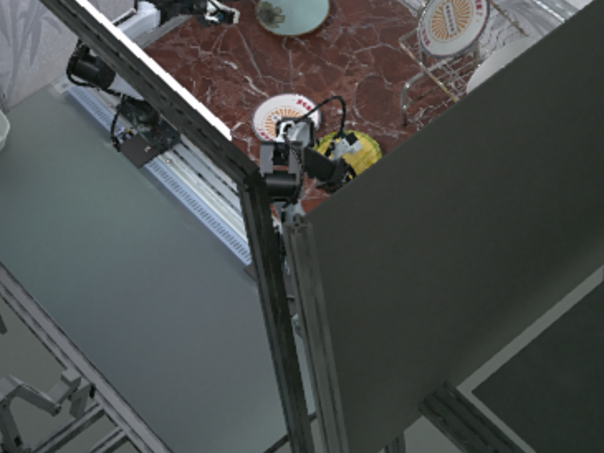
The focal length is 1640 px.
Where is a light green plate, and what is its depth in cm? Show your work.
Pixel: (298, 5)
Endpoints: (256, 9), (328, 9)
Span in the image = 328 - 256 = 72 px
Physical span ≈ 19.6 cm
Distance from the camera = focal length × physical span / span in the image = 1640 × 19.6 / 72 = 446.4 cm
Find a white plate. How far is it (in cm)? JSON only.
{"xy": [442, 19], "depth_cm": 388.2}
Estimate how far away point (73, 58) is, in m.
3.829
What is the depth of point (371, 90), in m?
4.237
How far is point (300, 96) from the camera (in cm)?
421.7
